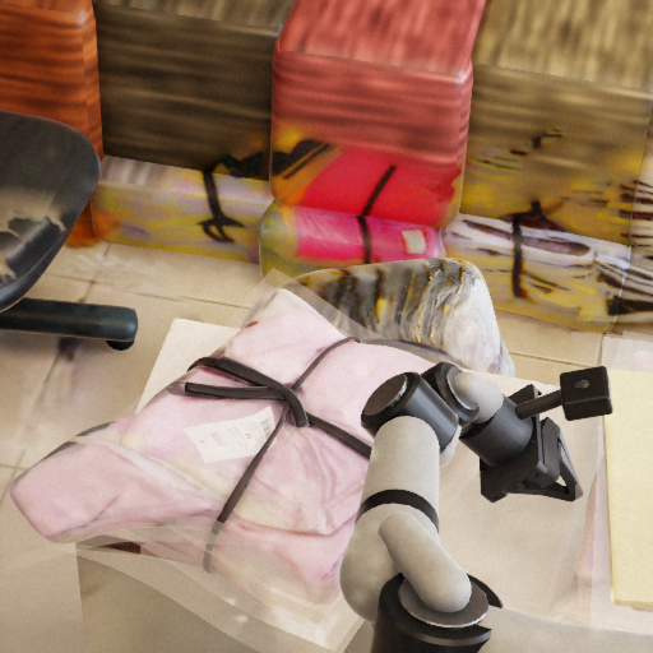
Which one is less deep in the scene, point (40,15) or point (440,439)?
point (440,439)

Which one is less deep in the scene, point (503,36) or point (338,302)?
point (338,302)

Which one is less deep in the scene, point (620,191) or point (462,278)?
point (462,278)

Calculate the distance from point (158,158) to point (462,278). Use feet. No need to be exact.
3

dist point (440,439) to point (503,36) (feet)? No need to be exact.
5

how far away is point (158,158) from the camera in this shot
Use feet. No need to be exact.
10

